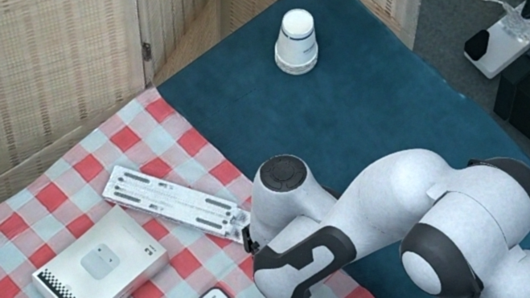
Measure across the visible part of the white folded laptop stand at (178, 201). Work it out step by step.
True size: about 6.3 cm
Opposite edges: (172, 221), (183, 186)
Apparent size = sqrt((183 - 172)^2 + (221 - 186)^2) = 37 px
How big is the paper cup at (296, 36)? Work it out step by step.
True size: about 10.4 cm
Opposite edges: (296, 8), (296, 66)
Apparent size = 66 - 8 = 58 px
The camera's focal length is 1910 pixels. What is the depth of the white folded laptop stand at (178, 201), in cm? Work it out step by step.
Distance from the camera = focal length * true size / apparent size = 1910 * 6.3 / 37 = 325.2 cm
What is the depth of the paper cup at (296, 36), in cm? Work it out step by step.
Distance from the camera = focal length * true size / apparent size = 1910 * 10.4 / 58 = 342.5 cm
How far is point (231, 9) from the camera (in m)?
3.88
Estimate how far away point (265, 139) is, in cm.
326.0
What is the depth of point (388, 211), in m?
2.50
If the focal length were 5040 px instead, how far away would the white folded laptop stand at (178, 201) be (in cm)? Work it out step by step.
Distance from the camera = focal length * true size / apparent size = 5040 * 6.3 / 37 = 858.2 cm
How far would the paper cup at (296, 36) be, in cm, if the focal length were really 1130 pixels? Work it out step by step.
Distance from the camera = focal length * true size / apparent size = 1130 * 10.4 / 58 = 202.6 cm
